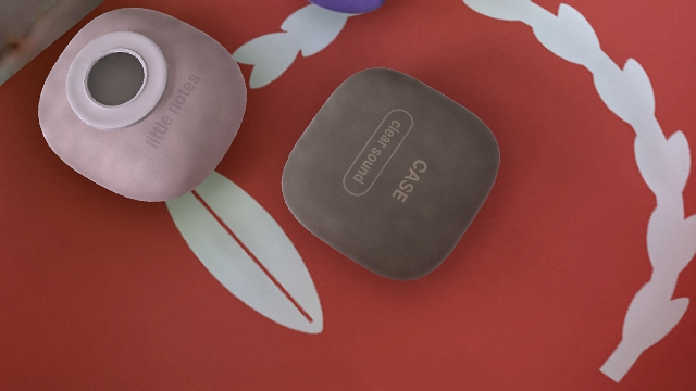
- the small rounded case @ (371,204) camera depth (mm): 207
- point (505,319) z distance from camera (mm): 222
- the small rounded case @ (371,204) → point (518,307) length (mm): 51
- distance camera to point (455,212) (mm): 208
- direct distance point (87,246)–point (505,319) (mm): 119
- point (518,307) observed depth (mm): 223
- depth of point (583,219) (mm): 228
